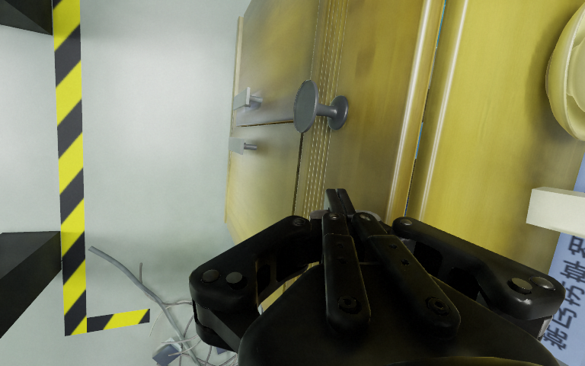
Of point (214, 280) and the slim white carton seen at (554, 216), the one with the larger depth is the slim white carton seen at (554, 216).
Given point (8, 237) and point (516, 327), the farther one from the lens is point (8, 237).
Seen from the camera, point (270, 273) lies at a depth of 4.1 in.
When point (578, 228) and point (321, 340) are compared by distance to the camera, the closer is point (321, 340).
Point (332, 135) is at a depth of 8.8 in.
